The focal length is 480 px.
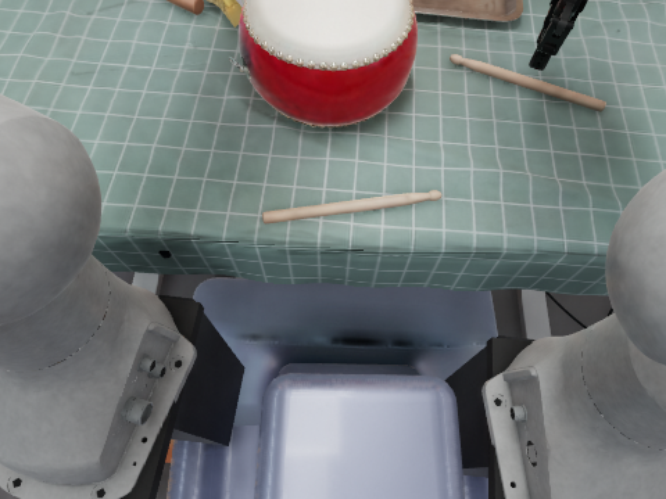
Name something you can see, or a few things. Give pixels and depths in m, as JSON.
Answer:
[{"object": "drumstick", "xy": [487, 69], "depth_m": 0.712}]

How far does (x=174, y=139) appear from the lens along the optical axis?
659mm

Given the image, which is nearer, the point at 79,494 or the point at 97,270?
the point at 97,270

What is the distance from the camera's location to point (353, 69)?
57.2 cm

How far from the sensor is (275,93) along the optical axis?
61.6 centimetres

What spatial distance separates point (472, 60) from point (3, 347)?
0.681 meters

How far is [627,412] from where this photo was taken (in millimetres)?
335

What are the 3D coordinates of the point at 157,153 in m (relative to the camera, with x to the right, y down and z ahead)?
(-0.234, -0.129, 0.647)

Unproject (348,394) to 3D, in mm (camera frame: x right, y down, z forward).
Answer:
(17, 149, 491)

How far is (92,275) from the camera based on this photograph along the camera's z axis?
0.375 metres

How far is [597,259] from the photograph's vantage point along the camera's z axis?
60.1cm

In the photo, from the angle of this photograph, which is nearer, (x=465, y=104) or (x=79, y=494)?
(x=79, y=494)

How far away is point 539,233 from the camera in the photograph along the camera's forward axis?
0.600m

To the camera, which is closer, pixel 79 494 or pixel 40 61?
pixel 79 494

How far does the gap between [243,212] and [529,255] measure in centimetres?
36.6

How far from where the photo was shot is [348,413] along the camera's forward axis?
0.483m

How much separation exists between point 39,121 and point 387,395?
1.295 feet

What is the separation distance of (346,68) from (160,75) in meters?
0.310
